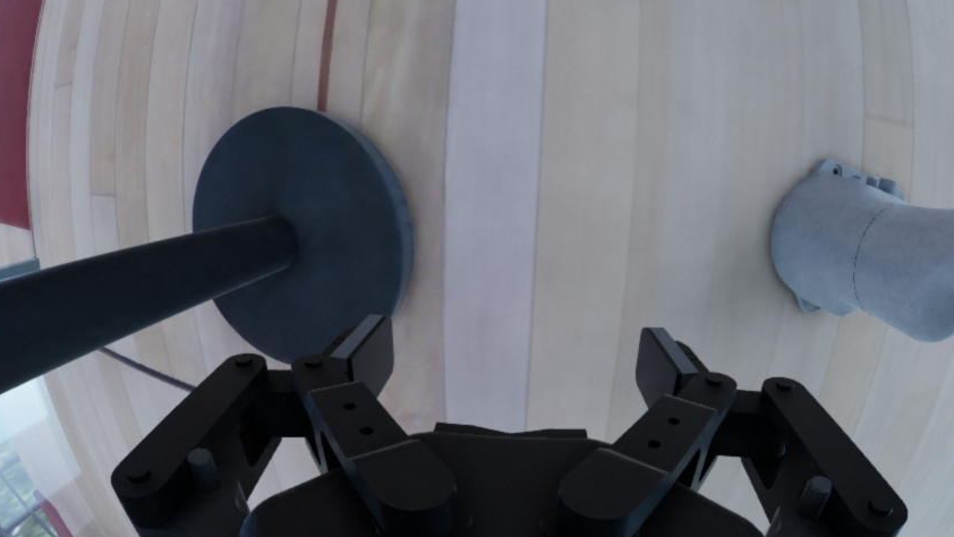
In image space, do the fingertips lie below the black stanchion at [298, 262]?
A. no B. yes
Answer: B
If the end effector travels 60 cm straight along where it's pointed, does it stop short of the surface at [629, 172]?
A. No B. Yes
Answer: A
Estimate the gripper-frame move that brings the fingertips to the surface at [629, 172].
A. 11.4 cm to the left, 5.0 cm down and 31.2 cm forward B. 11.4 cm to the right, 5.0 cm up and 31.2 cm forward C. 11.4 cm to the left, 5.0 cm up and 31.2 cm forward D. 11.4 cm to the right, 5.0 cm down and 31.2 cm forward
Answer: B
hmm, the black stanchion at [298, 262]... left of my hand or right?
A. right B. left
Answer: B
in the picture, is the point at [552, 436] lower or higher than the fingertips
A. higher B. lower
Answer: B
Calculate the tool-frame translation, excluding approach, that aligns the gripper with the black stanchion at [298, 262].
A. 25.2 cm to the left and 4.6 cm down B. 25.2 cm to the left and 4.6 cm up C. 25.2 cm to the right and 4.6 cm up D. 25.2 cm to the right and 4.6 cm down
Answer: A
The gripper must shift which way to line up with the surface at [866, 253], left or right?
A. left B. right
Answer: B
